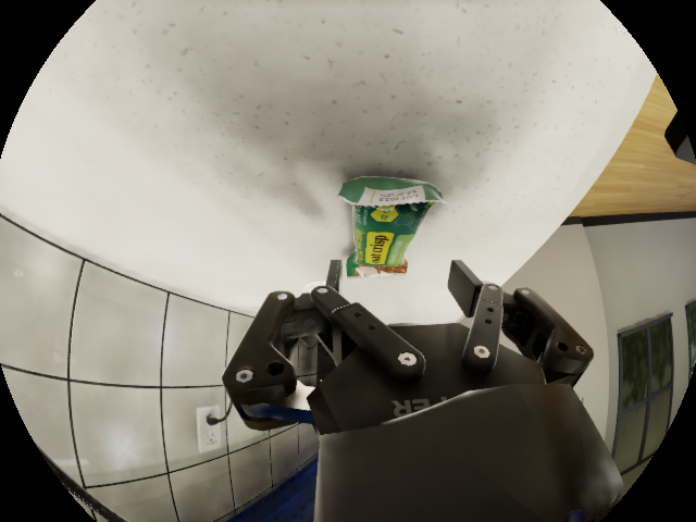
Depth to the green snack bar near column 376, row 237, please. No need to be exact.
Approximately 16 cm.
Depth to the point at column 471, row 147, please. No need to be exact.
Approximately 11 cm.
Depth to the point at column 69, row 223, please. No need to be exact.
Approximately 15 cm.
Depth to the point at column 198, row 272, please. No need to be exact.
Approximately 30 cm.
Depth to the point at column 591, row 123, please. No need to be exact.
Approximately 7 cm.
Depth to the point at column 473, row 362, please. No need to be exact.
Approximately 7 cm.
